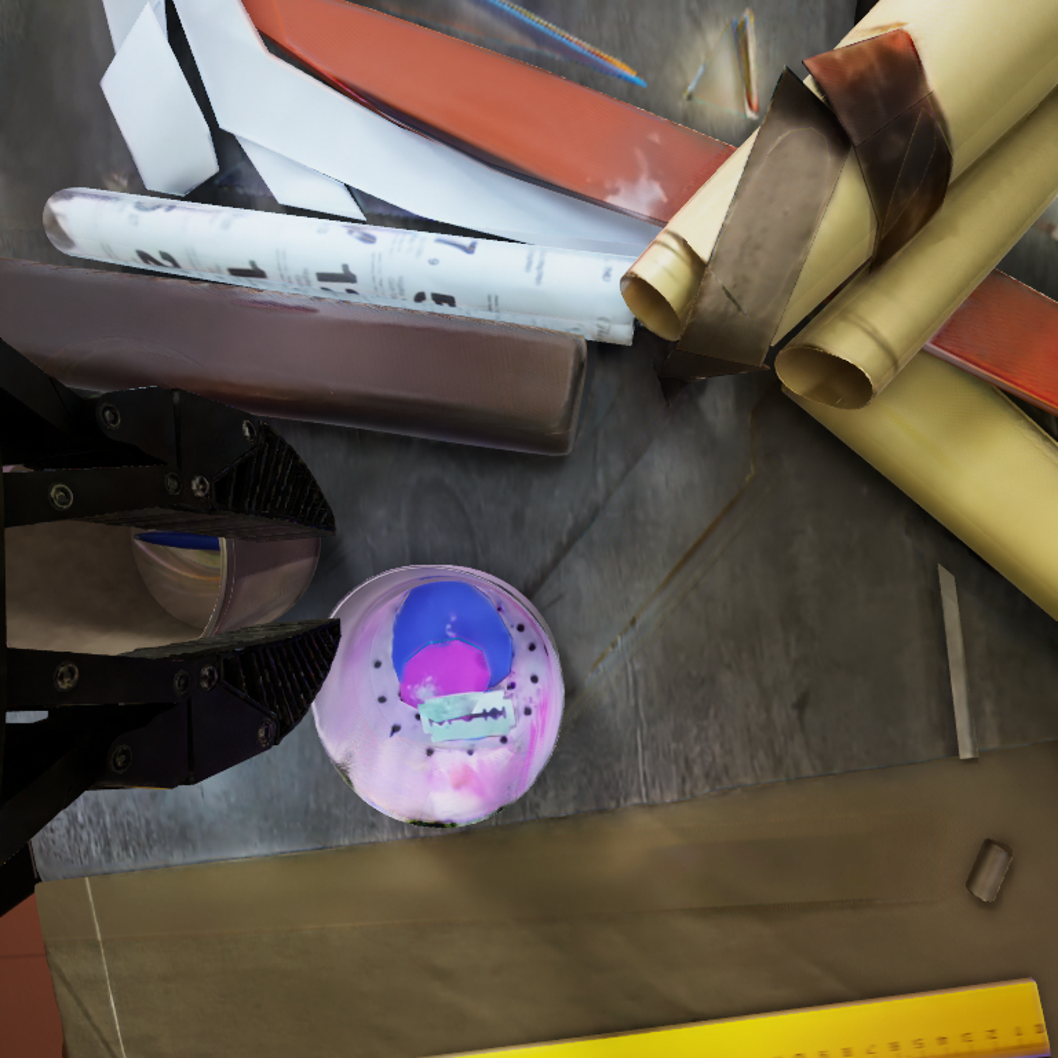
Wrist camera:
The physical length of the razor blade comes to roughly 0.043 m.
Of the pair the razor blade and the beige roll at (933, 153), the one farther out is the razor blade.
The reddish-orange strip at (610, 150) lies at roughly 0.234 m from the camera.
The z-distance from the camera to the pink dish is 0.261 m.
